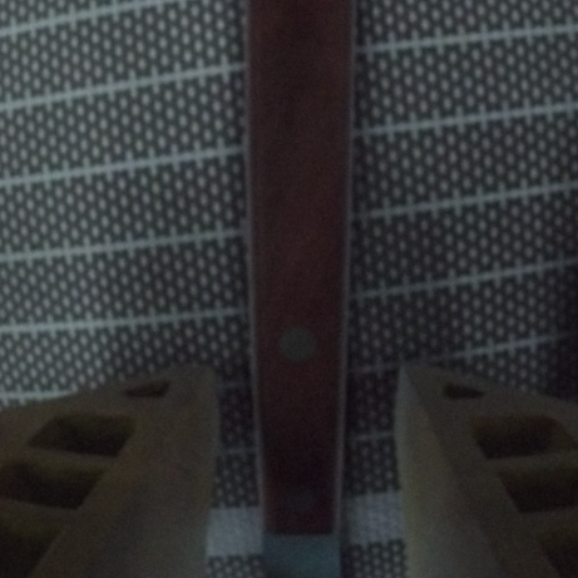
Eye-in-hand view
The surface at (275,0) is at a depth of 0.079 meters.
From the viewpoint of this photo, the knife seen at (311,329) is 0.090 meters away.
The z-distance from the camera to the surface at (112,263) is 0.099 meters.
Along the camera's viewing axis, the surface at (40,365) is 0.105 meters out.
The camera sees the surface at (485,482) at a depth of 0.058 meters.
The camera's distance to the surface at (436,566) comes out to 0.068 meters.
